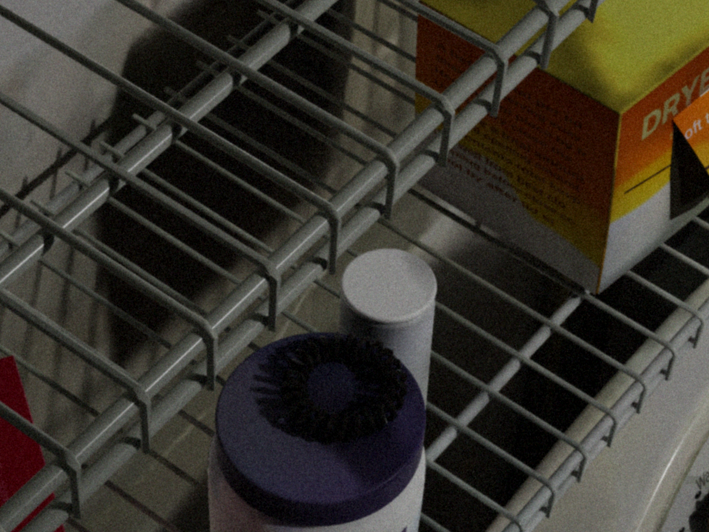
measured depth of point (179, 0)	114.7 centimeters
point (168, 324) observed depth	133.5 centimeters
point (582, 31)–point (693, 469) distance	33.1 centimeters
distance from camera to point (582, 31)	97.5 centimeters
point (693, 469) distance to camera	120.7 centimeters
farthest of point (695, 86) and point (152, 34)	point (152, 34)
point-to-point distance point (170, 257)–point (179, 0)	20.2 centimeters
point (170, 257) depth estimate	129.5 centimeters
